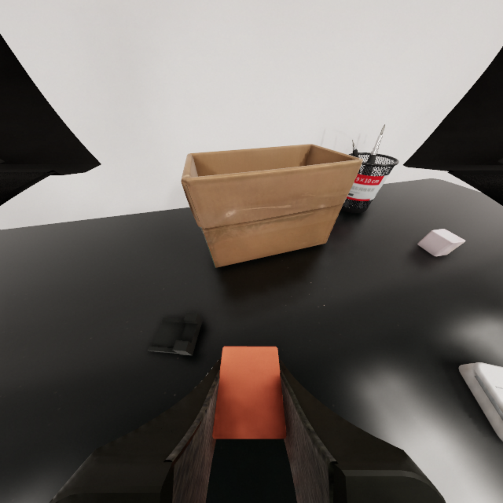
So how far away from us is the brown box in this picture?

about 13.7 cm

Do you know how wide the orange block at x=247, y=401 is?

about 3.3 cm

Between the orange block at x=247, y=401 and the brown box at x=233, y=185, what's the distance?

about 15.1 cm

